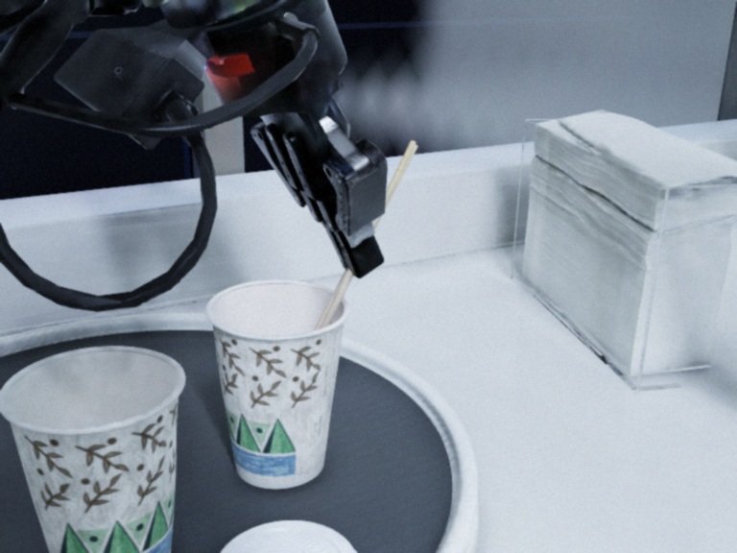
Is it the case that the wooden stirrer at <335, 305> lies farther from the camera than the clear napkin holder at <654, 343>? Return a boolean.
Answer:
false
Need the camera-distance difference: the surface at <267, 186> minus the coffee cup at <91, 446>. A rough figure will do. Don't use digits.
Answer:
fifty centimetres
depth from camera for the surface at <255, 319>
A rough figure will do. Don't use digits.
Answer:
fifty-six centimetres
